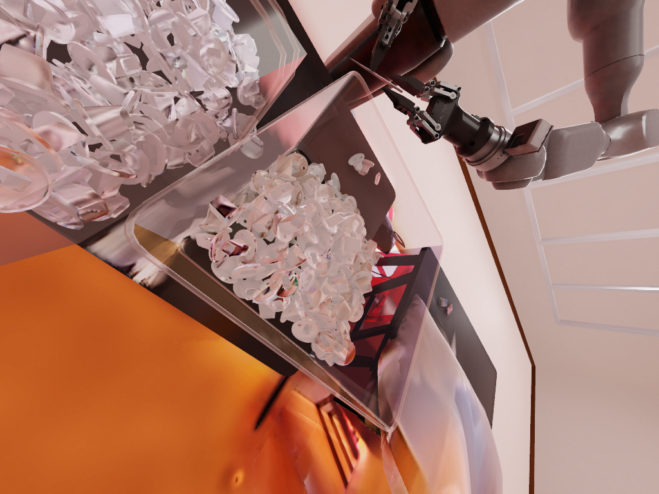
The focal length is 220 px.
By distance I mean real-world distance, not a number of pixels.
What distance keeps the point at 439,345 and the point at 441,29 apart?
0.84 metres

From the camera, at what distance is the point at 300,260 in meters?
0.25

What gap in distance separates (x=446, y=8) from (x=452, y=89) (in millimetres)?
399

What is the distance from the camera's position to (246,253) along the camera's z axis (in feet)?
0.74

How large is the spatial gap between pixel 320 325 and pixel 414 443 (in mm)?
294

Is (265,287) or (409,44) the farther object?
(409,44)

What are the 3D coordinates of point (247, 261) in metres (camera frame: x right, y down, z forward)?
(-0.087, 0.015, 0.231)

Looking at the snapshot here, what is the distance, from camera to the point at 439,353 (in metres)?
0.50

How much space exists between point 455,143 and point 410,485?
1.938ft

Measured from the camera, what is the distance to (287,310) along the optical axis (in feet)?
0.85

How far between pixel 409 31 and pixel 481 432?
113.6 cm

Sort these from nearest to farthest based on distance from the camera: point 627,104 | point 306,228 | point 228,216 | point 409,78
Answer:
point 228,216 → point 306,228 → point 409,78 → point 627,104

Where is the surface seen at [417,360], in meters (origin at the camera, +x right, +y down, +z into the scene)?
(0.181, 0.232, 0.444)

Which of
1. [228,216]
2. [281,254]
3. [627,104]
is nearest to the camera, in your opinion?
[228,216]

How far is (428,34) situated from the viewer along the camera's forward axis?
61.0 cm

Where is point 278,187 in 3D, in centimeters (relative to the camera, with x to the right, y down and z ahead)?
(-5.6, -6.5, 23.8)

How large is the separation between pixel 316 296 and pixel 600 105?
843 mm

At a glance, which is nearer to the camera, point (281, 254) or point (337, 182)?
point (281, 254)

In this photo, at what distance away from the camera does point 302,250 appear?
0.26 metres

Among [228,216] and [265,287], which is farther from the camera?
[265,287]

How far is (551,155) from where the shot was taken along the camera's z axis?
0.43 metres

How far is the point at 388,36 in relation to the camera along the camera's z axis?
321 millimetres

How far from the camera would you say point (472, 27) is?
0.56 meters
